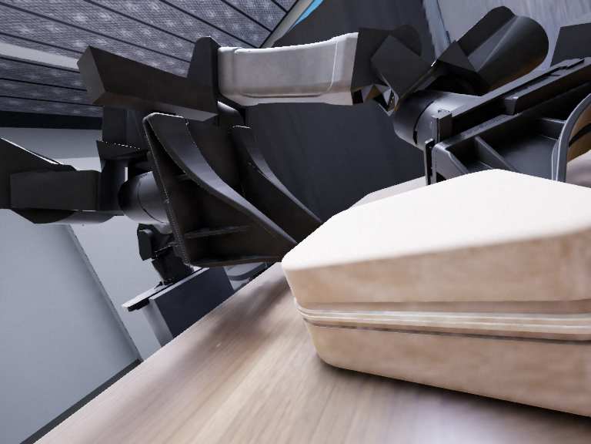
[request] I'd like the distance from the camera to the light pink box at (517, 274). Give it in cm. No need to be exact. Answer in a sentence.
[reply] From the viewpoint of this photo, the light pink box at (517, 274) is 4 centimeters away.
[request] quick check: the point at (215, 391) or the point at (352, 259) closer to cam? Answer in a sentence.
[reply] Comparing the point at (215, 391) with the point at (352, 259), the nearer to the camera is the point at (352, 259).
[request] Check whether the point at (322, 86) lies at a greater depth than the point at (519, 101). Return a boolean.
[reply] true
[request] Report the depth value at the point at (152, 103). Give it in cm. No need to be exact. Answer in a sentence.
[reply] The point at (152, 103) appears at a camera distance of 15 centimeters.
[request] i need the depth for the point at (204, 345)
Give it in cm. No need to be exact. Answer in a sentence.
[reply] The camera depth at the point at (204, 345) is 14 centimeters.
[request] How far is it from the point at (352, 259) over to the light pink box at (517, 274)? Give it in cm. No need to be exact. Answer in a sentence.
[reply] From the point at (352, 259) to the light pink box at (517, 274) it is 4 centimeters.
